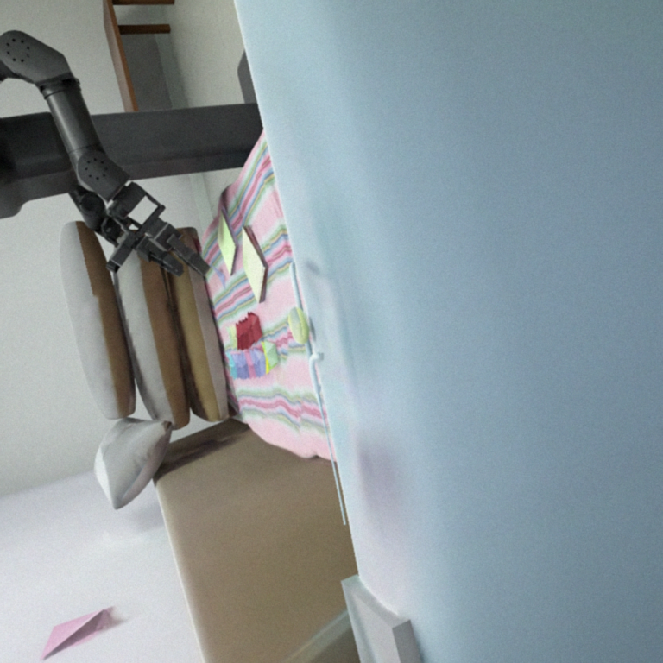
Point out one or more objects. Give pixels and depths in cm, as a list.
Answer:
- white brown cushion (98, 307): 187.4 cm
- grey pillow (131, 462): 174.3 cm
- sheet (223, 236): 160.6 cm
- white cable (318, 389): 54.2 cm

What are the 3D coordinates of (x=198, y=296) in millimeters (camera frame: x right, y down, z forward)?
(-487, -129, 2028)

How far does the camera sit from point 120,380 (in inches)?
73.76

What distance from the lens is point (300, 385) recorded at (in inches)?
49.88

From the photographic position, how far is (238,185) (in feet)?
4.58

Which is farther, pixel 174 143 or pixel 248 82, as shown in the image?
pixel 248 82

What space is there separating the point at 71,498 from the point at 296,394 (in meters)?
1.96

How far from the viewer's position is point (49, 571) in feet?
5.53

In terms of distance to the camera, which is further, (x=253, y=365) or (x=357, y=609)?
(x=253, y=365)

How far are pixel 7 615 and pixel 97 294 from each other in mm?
972

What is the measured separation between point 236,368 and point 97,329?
501 mm

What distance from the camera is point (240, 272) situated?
61.50 inches

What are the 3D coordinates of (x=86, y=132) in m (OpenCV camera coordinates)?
(-0.533, -0.433, 1.200)

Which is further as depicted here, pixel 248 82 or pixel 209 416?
pixel 209 416

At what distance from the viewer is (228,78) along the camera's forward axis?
2.78m

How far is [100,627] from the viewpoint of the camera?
1225 millimetres

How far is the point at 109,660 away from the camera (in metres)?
1.07

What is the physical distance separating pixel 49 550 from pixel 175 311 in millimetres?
935
